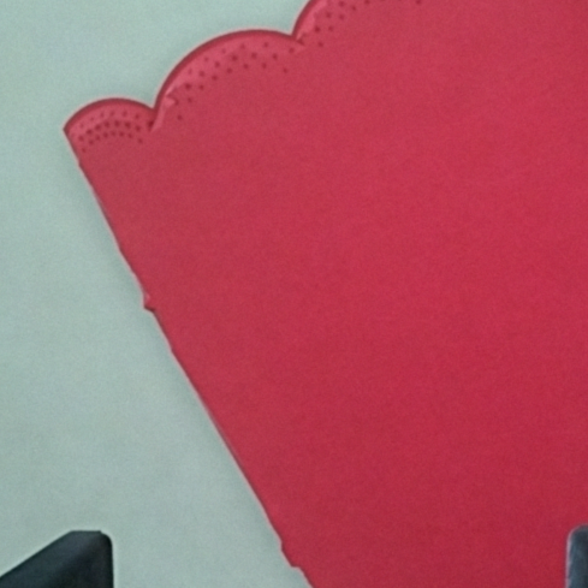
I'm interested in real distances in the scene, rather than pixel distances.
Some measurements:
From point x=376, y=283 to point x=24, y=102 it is 3.8 inches.
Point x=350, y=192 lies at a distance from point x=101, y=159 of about 2.4 inches.
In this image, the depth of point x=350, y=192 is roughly 8.7 inches.
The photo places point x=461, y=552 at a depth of 9.5 inches.
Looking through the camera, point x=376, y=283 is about 8.9 inches away.
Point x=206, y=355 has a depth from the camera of 9.4 inches.
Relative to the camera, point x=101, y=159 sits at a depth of 9.0 inches.
